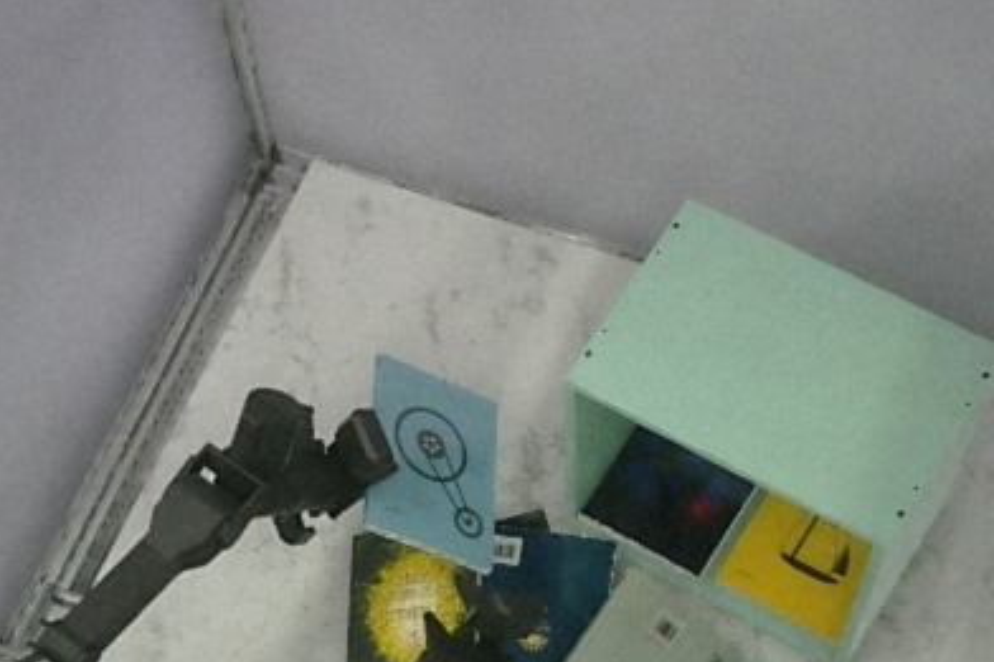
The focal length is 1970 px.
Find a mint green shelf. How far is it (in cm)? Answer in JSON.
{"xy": [848, 407], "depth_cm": 186.6}
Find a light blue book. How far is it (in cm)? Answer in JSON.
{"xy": [460, 422], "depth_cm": 208.8}
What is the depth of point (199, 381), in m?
2.350
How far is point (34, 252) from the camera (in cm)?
203.3
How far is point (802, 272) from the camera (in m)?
1.926
